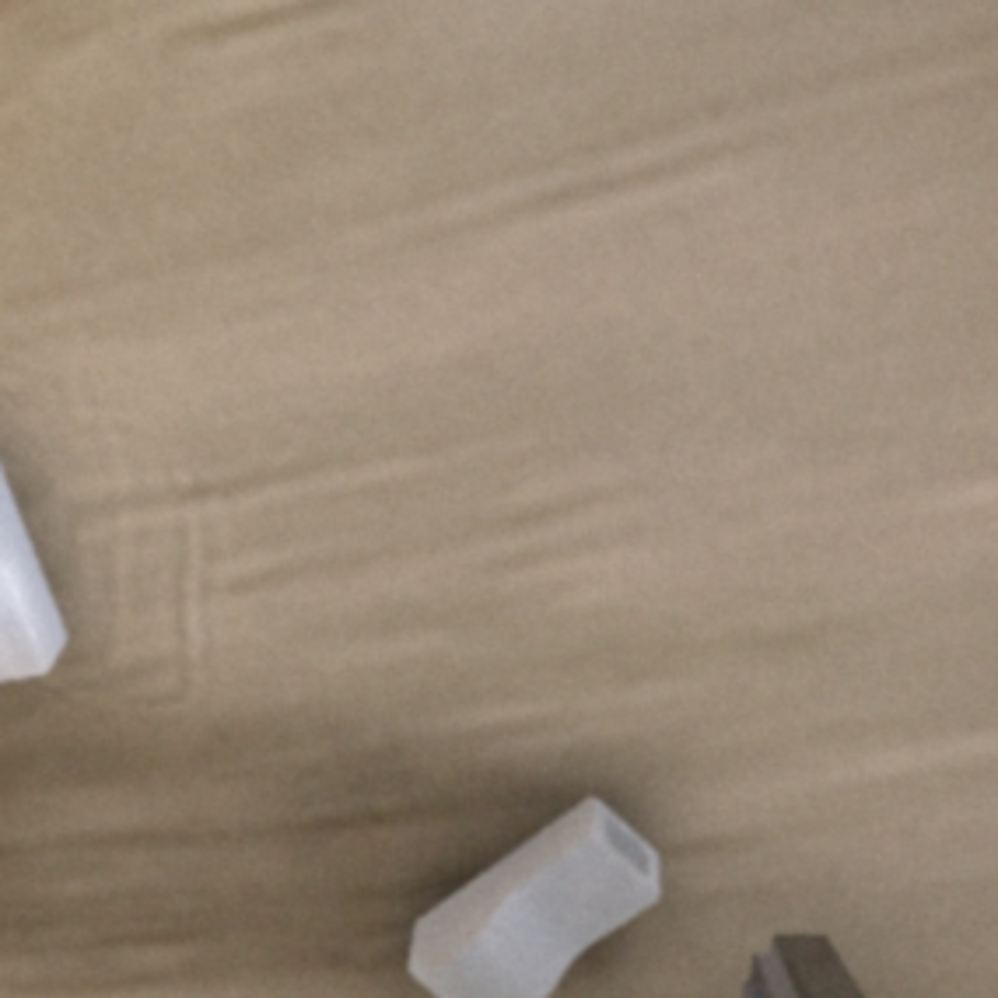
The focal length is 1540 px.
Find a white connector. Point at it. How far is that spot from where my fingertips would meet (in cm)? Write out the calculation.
Where the fingertips would meet: pixel (271, 952), depth: about 15.0 cm
White connector: pixel (579, 901), depth: about 15.5 cm
Ahead = object depth - fingertip depth = 15.5 - 15.0 = 0.5 cm
Right of the fingertips: about 3.1 cm
Down from the fingertips: about -0.3 cm
Distance = sqrt(ahead^2 + right^2 + down^2) = sqrt(0.5^2 + 3.1^2 + (-0.3)^2) = 3.2 cm
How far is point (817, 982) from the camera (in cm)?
12.9
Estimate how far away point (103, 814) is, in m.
0.173
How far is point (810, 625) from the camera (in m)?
0.147
